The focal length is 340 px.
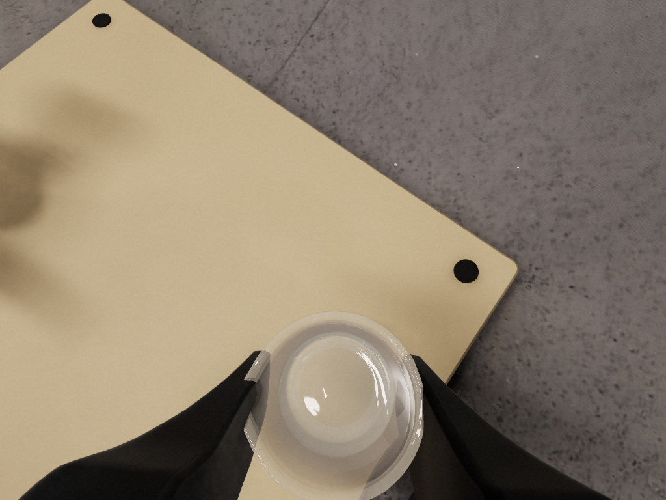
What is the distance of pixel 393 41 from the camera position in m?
0.28

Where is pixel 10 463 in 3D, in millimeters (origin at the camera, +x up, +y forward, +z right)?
(-109, 175, -164)

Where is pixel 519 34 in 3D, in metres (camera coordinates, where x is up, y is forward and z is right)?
(0.175, 0.280, 0.152)

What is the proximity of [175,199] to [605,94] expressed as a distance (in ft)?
1.05

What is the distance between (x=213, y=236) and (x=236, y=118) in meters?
0.09

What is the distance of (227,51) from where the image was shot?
27.7 centimetres

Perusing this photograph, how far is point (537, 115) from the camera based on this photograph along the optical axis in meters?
0.26

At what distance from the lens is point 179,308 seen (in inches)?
7.81

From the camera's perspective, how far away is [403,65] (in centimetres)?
27.2

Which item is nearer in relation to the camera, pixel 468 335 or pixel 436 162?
pixel 468 335

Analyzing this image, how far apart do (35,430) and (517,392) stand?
0.26 meters

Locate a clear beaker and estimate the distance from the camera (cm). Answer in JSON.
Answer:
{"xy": [353, 398], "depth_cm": 12.7}

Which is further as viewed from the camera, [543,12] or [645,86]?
[543,12]

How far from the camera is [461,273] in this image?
0.660 ft

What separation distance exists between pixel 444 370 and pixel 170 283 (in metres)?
0.16

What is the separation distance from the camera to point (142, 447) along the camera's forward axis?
0.06 m

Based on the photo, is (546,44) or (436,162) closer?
(436,162)

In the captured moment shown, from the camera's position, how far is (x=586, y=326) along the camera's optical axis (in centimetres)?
21.0
